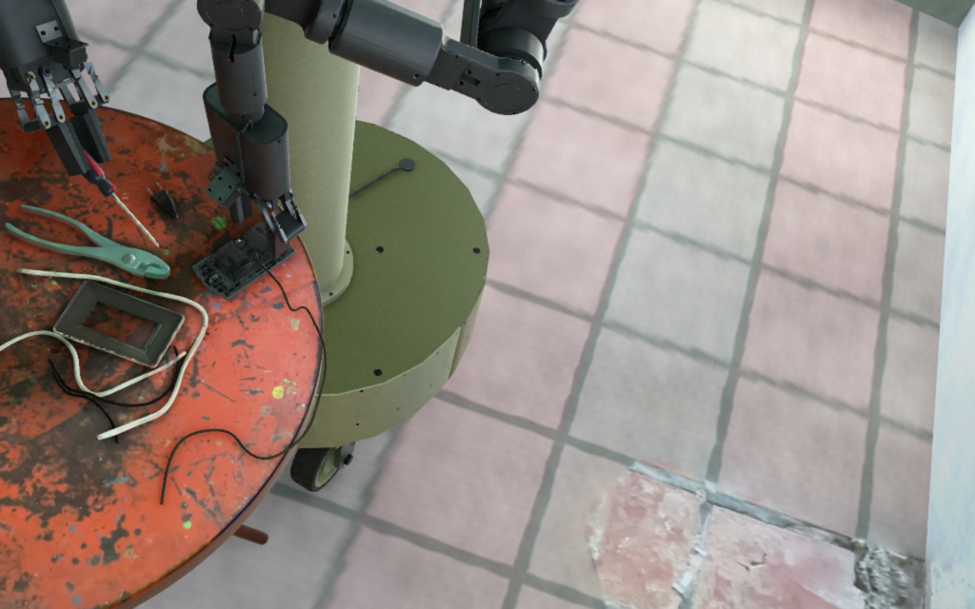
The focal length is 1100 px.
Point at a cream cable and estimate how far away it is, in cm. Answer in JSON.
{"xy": [193, 347], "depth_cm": 120.2}
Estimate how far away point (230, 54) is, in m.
1.04
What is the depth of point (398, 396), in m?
1.72
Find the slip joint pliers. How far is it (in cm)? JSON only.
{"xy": [113, 255], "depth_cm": 124.4}
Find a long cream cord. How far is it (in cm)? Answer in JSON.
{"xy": [86, 389], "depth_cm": 115.0}
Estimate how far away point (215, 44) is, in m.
1.00
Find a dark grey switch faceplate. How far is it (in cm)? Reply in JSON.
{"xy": [129, 304], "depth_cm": 122.0}
